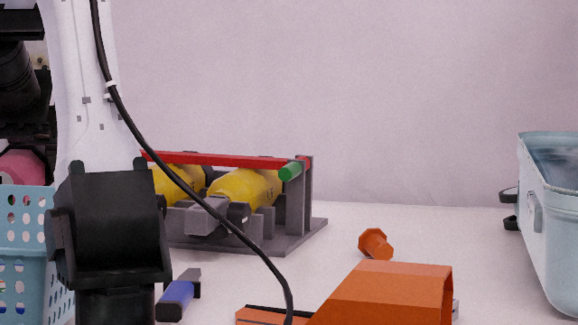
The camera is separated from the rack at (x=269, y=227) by five feet.
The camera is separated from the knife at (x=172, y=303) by four feet.
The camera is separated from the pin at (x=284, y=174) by five feet.
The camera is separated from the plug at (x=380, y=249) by five feet.
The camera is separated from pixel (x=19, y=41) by five feet.
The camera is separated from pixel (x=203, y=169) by six feet.
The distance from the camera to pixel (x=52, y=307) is four feet.
